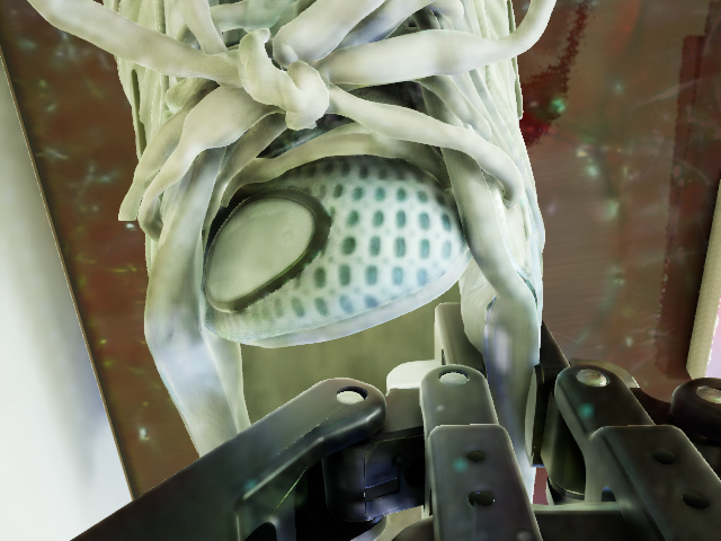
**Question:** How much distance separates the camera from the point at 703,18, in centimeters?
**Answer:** 29.3

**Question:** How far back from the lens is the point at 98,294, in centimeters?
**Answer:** 33.8

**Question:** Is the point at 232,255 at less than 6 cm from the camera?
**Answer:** no

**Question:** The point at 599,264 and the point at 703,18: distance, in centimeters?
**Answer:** 11.3

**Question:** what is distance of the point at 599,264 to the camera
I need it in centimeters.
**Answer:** 32.8

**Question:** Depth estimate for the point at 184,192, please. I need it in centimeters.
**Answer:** 10.7

